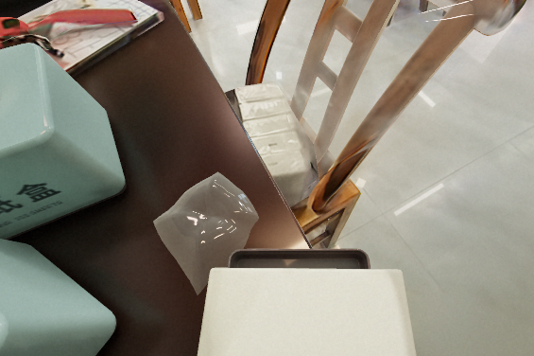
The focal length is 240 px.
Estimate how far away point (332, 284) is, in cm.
11.2
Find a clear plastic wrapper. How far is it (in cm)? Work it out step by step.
Position in the image: (207, 204)
Endpoints: (175, 258), (245, 194)
Apparent span = √((245 − 175)² + (258 − 194)²) = 95 px
Physical span ≈ 7.6 cm
Depth = focal length × physical span ÷ apparent span = 240 × 7.6 ÷ 95 = 19.2 cm
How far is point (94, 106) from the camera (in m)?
0.228
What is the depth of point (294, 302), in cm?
10.9
